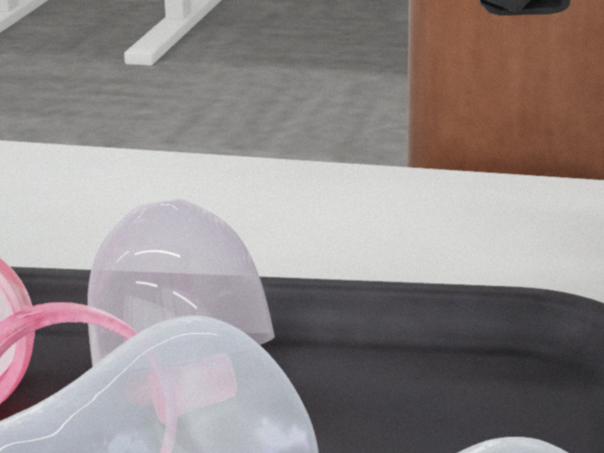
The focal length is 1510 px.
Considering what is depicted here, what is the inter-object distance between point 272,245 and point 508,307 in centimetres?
12.6

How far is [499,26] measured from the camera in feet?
2.378

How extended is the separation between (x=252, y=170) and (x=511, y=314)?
0.204 metres

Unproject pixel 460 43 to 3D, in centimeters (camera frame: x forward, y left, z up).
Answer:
(74.2, -7.8, 9.0)

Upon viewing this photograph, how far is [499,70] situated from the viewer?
733 millimetres

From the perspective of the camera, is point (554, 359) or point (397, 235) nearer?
point (554, 359)

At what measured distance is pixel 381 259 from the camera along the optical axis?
0.598 meters

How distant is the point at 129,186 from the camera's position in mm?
676

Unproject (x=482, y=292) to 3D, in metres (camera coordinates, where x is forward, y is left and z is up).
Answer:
(0.524, -0.063, -0.023)

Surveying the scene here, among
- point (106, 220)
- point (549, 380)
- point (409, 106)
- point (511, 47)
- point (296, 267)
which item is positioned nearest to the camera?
point (549, 380)

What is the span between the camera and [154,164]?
701mm

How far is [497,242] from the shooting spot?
611 millimetres

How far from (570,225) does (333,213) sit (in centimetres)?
10.0

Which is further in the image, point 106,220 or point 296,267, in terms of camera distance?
point 106,220

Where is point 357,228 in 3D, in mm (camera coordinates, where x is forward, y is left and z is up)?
(628, -23, -1)

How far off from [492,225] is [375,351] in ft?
0.419

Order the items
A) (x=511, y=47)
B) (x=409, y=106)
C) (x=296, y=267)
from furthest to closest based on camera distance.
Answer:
(x=409, y=106) > (x=511, y=47) > (x=296, y=267)

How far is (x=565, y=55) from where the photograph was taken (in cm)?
72.0

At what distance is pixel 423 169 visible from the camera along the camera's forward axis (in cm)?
68.8

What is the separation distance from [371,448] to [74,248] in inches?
7.84

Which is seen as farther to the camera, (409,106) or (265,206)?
(409,106)

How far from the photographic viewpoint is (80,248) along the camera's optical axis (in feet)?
2.014

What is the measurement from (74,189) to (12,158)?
54 mm
